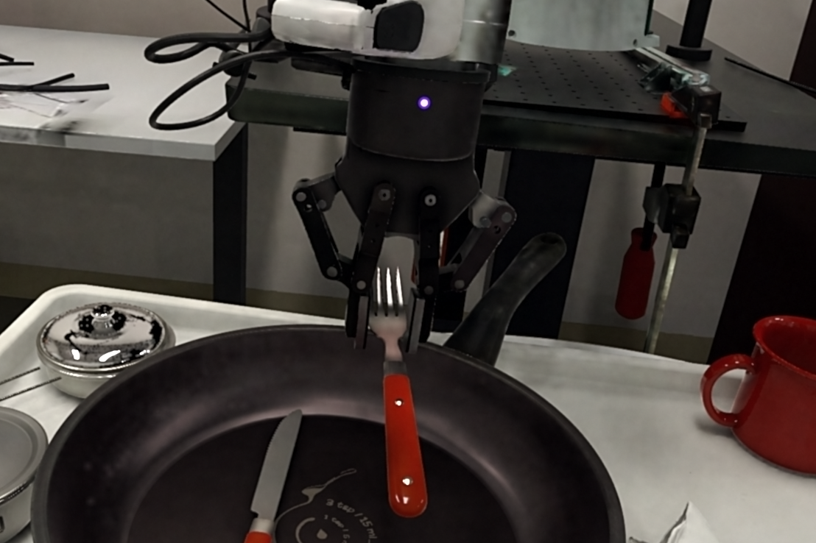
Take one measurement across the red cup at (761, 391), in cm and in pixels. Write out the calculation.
Real size: about 9.8 cm
Opposite edges: (761, 319), (761, 458)
Size in pixels = 458 - 319 = 139 px
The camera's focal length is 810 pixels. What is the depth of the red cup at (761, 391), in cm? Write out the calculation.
Depth = focal length * real size / size in pixels = 810 * 9.8 / 139 = 57.1 cm
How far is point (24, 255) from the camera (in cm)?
216.2
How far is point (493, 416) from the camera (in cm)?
54.4
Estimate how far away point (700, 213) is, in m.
1.953
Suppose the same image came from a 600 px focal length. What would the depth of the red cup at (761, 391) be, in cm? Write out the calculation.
Depth = focal length * real size / size in pixels = 600 * 9.8 / 139 = 42.3 cm
